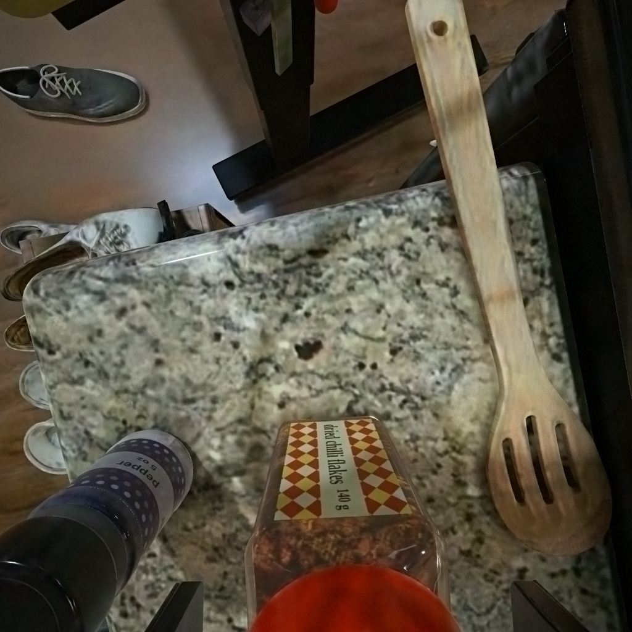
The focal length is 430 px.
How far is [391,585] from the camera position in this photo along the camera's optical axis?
9.8 cm

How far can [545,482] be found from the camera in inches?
9.00

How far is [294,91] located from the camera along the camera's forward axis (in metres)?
0.622

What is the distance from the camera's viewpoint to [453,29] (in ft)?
0.692

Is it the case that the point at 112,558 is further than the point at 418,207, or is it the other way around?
the point at 418,207

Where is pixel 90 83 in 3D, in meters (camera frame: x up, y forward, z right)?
(0.533, 0.976, -0.517)

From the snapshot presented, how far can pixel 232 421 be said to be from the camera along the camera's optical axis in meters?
0.229

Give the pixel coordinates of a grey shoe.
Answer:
(96, 85)

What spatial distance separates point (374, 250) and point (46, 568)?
18.2 cm

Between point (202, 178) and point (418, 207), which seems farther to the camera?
point (202, 178)

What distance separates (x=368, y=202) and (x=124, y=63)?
1094 mm

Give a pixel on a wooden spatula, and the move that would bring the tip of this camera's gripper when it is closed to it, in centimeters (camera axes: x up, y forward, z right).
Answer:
(461, 145), offset (17.2, 8.3, 6.2)

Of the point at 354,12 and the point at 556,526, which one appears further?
the point at 354,12

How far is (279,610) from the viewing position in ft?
0.321

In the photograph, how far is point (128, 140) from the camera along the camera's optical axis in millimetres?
1044

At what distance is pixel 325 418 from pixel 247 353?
2.14 inches

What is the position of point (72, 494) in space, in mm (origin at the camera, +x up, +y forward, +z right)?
(-64, 152, -87)

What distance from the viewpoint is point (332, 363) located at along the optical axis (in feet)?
0.747

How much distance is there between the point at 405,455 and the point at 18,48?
1319 millimetres
